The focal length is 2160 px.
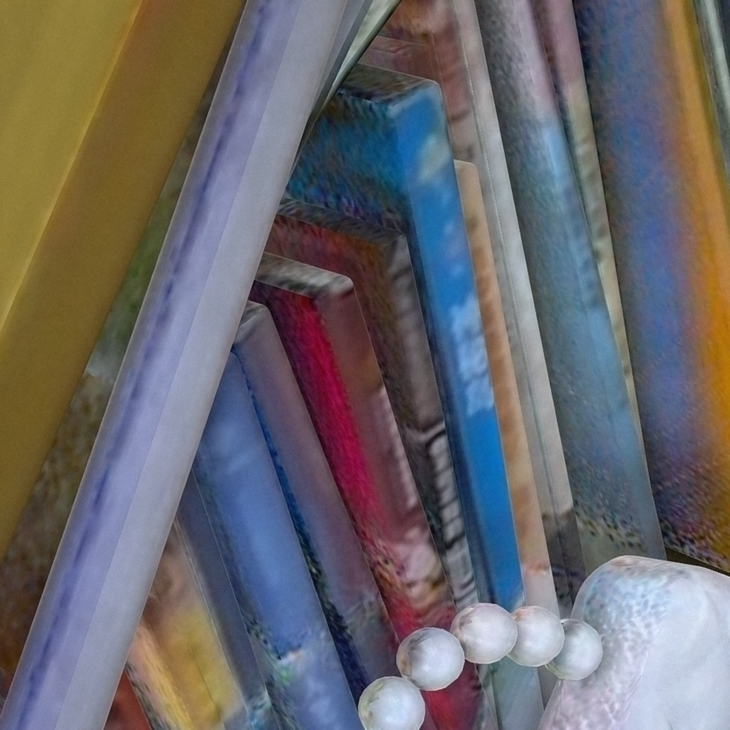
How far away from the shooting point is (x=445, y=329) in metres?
0.44

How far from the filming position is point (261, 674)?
443 mm

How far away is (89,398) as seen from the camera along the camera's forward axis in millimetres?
425

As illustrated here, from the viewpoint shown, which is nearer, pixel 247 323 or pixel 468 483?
pixel 247 323

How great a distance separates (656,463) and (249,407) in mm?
136

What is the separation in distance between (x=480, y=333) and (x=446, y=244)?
0.02 meters

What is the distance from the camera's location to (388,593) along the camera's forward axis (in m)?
0.46

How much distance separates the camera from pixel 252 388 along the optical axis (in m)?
0.42

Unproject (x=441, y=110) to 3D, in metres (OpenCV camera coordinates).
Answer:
(0.015, -0.049, 0.421)

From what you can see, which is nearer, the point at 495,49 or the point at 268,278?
the point at 268,278

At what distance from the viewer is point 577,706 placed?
0.45 metres

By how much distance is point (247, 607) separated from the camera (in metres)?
0.44

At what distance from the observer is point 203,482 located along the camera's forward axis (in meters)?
0.43

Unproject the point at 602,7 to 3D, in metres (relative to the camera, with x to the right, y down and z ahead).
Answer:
(0.050, -0.075, 0.456)

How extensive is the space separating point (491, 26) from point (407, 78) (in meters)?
0.05

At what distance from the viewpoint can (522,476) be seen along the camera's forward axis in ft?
1.57

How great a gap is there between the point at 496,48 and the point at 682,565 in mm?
118

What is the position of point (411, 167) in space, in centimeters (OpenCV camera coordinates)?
(0.9, -3.8, 41.9)

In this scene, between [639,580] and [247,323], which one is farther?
[639,580]

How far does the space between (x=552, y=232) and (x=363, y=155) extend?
0.236ft

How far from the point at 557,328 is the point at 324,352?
0.309 ft
